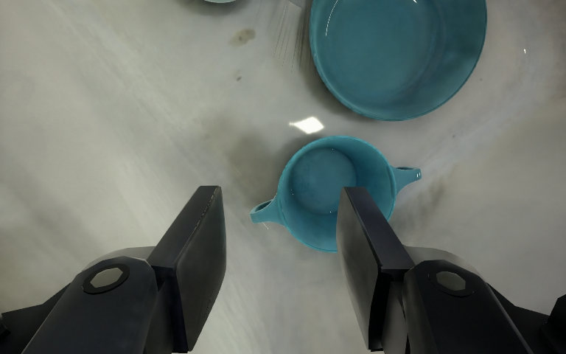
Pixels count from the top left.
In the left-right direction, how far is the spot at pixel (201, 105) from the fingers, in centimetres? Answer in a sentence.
Measured sideways from the fingers, the position of the spot at pixel (201, 105) is 7.8cm to the left.
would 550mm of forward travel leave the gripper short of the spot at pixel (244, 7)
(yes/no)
no
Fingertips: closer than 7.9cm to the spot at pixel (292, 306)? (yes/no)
no
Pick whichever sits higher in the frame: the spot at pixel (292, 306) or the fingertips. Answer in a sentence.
The fingertips are higher in the frame.
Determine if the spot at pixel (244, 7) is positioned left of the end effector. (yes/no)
yes
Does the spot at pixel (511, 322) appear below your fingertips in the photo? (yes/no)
Yes.
